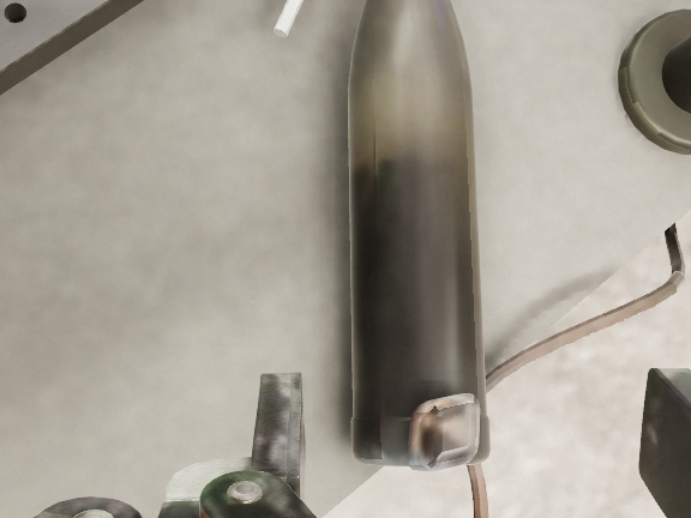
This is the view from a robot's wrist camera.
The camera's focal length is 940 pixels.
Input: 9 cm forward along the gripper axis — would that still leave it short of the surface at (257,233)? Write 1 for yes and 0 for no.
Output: 1
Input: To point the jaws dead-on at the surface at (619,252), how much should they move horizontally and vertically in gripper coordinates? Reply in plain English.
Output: It's 8.1 cm right and 1.6 cm down.
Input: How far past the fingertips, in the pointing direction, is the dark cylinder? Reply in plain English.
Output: Something like 10.5 cm.
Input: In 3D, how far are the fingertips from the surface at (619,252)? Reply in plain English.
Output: I'd put it at 17.3 cm.
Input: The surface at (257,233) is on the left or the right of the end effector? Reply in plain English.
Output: It's left for the surface at (257,233).
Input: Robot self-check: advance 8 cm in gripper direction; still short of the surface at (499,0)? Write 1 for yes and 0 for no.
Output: 1
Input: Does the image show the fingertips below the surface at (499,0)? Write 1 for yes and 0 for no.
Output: 1.
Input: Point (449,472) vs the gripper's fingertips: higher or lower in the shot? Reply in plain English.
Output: Point (449,472) is lower in the shot.
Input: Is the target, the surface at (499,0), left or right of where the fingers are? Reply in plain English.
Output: My answer: right.
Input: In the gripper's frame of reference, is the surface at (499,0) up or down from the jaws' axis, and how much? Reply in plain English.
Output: Go 6.6 cm up.
